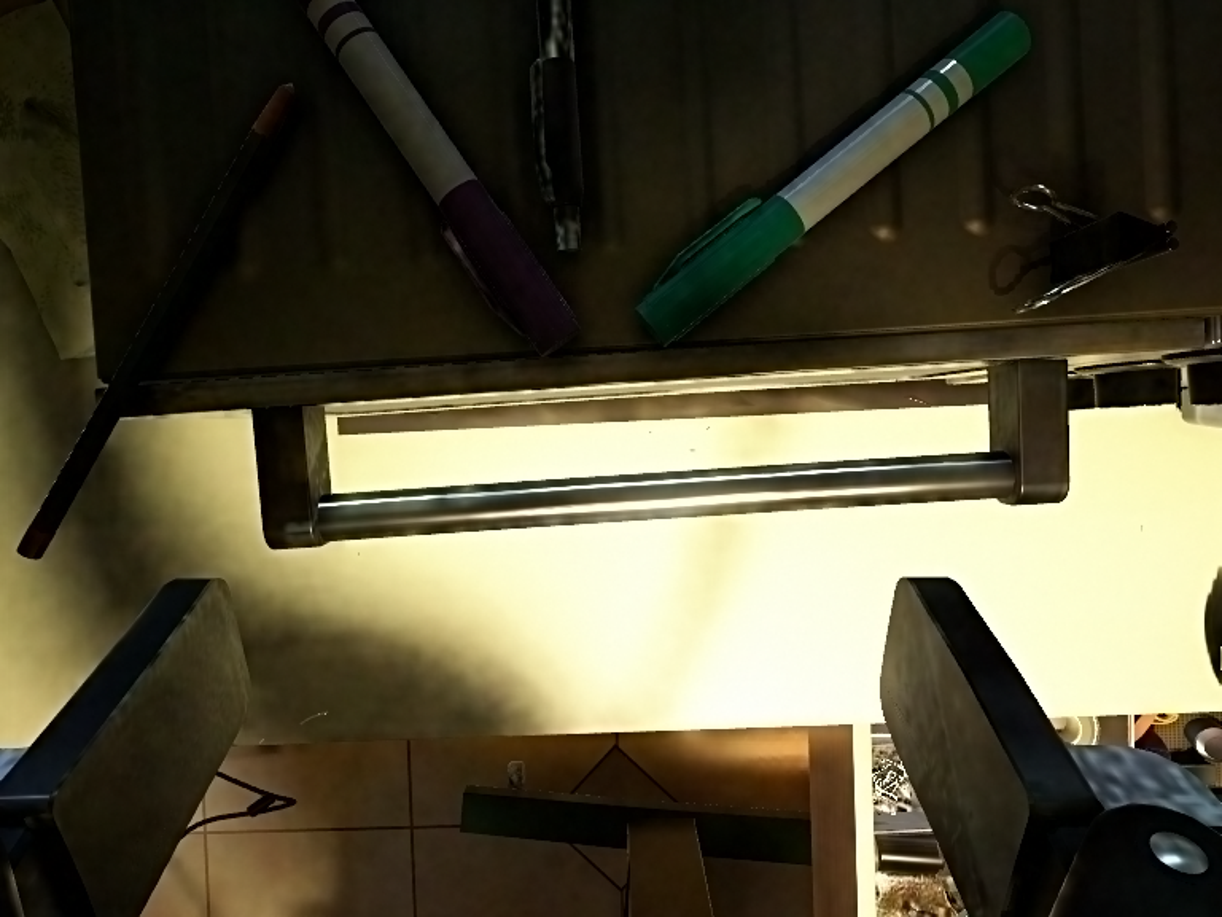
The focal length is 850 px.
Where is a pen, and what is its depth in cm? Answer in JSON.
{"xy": [549, 110], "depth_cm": 25.2}
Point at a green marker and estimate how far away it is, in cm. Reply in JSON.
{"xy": [707, 273], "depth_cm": 24.9}
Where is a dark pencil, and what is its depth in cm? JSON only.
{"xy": [266, 134], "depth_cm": 25.6}
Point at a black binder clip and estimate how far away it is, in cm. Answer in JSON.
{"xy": [1119, 250], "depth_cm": 22.9}
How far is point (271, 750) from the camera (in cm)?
146.9
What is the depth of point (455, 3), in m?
0.261
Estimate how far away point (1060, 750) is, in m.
0.079
